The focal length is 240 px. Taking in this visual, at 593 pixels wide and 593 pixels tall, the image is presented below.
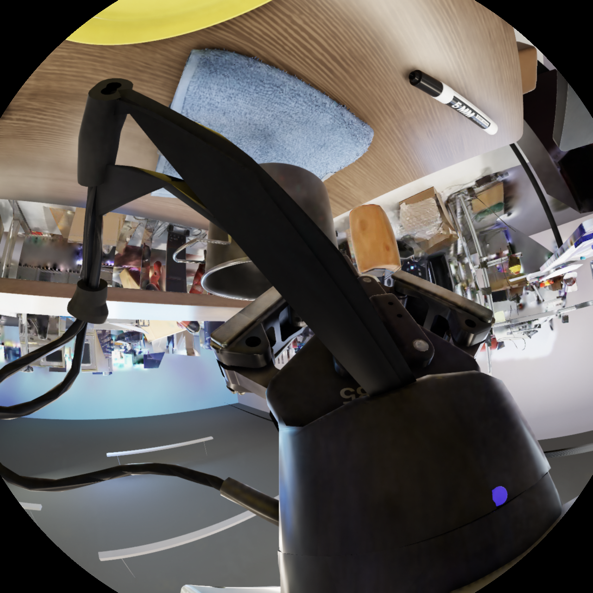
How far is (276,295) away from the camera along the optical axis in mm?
109

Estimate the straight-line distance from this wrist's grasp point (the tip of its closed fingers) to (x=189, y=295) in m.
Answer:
0.172

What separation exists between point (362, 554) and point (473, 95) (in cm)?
29.0

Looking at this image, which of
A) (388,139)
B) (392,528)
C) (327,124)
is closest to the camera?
(392,528)

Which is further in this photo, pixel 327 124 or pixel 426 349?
pixel 327 124

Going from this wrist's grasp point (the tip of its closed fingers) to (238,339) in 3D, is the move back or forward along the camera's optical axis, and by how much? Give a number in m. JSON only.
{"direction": "back", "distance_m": 0.083}

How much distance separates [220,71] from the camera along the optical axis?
0.313 ft

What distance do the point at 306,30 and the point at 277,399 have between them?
207mm

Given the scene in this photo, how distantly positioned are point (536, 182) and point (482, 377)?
1507 mm

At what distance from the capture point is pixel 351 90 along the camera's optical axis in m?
0.139

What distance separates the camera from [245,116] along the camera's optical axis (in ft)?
0.451

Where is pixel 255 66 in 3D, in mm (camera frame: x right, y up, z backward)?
(-26, 147, -100)

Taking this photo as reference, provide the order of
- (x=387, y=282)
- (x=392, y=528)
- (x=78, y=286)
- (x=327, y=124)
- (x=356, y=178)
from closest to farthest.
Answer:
(x=392, y=528)
(x=78, y=286)
(x=327, y=124)
(x=356, y=178)
(x=387, y=282)

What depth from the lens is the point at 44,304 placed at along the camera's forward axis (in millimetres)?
156

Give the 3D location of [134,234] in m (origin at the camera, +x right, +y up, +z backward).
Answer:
(-1.223, 0.466, -1.466)

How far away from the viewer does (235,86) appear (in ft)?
0.358

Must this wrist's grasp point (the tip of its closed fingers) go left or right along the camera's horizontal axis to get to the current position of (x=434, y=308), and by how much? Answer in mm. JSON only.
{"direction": "right", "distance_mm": 41}

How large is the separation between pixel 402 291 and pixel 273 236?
9.8 cm

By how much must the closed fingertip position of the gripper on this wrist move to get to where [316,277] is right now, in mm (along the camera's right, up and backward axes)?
(-25, -18, 130)

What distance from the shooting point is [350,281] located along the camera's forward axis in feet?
0.133

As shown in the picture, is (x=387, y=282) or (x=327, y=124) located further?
(x=387, y=282)

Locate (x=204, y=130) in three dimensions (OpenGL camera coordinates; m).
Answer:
(-0.018, 0.033, -0.037)

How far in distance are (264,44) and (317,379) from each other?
0.651 feet

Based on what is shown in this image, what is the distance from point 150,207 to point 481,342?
350mm

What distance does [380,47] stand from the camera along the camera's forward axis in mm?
95

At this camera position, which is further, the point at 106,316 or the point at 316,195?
the point at 316,195

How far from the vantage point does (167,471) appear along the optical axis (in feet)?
0.206
